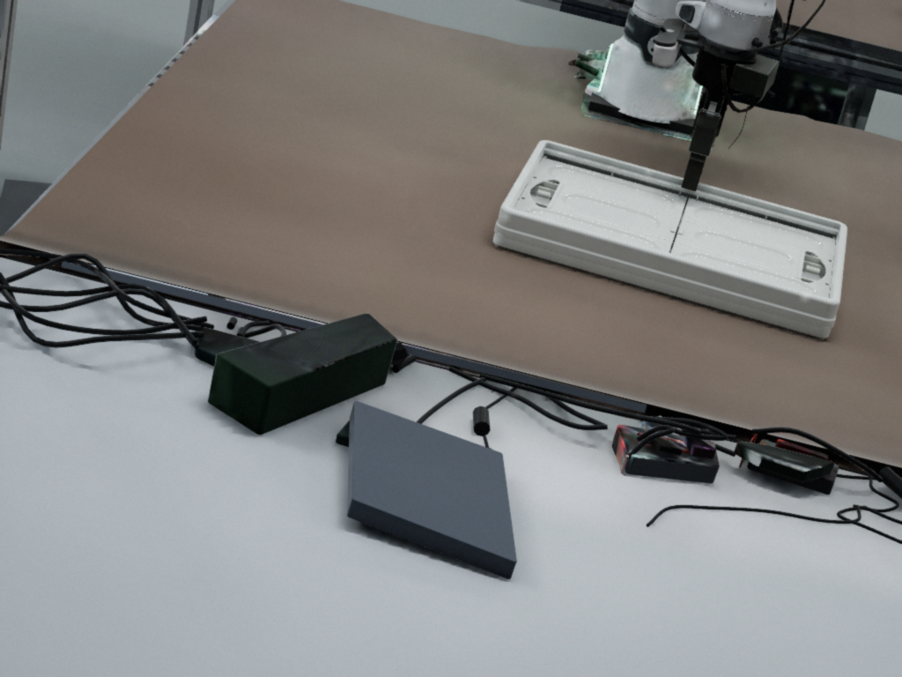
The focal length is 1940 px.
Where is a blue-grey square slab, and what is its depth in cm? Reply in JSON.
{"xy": [439, 511], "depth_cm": 173.3}
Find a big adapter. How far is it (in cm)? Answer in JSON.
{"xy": [324, 364], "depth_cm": 187.4}
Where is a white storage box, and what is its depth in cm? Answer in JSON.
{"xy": [793, 286], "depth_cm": 236.9}
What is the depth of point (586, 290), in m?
2.306
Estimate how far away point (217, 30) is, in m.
2.872
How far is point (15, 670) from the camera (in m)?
1.450
